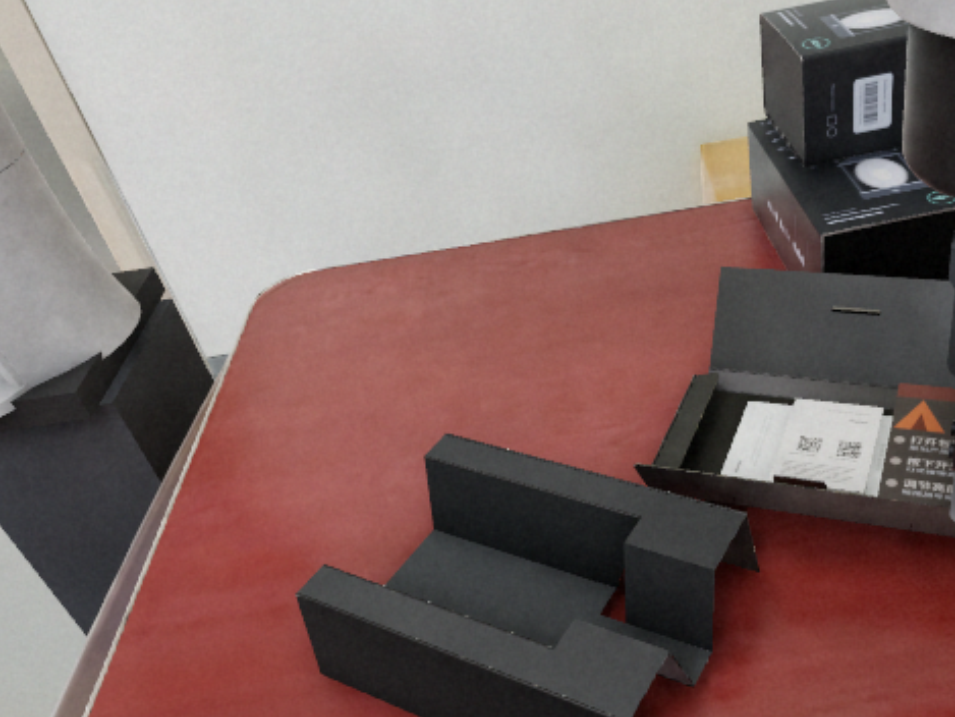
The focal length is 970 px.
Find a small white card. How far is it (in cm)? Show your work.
Position in the image: (811, 447)
Opposite edges: (784, 437), (873, 450)
Size in the image = sqrt((873 - 784)**2 + (450 - 437)**2) = 90 px
Physical size ~ 4.9 cm
Depth = focal length * physical size / size in the image = 970 * 4.9 / 90 = 52.8 cm
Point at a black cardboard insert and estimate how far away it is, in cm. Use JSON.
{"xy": [481, 581], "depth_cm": 50.0}
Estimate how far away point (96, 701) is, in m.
0.48
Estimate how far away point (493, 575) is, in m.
0.50
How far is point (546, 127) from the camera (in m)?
1.88
